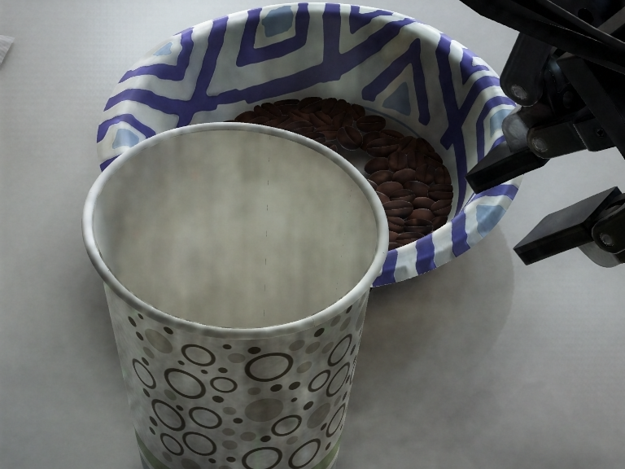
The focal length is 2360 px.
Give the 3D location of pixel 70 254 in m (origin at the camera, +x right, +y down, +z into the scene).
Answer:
(-0.086, 0.007, 0.839)

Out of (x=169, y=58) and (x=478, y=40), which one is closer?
(x=169, y=58)

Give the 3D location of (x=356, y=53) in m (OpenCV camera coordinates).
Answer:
(0.017, -0.068, 0.883)

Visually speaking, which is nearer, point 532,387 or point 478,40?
point 532,387

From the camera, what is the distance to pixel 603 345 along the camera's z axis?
81.0 centimetres

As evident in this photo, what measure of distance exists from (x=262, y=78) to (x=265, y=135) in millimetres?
173

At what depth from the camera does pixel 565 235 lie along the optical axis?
0.76 meters

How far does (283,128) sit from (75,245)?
93mm

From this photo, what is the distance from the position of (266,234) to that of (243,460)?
0.08 m

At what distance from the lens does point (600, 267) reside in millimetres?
837

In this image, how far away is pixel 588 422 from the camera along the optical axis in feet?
2.57

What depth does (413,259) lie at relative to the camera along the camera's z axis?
0.79m

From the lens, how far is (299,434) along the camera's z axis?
2.307 ft

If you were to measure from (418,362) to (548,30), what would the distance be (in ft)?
0.83

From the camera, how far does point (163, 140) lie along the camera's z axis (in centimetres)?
71.3

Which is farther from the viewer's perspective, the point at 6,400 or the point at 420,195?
the point at 420,195

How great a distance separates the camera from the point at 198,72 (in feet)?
2.86
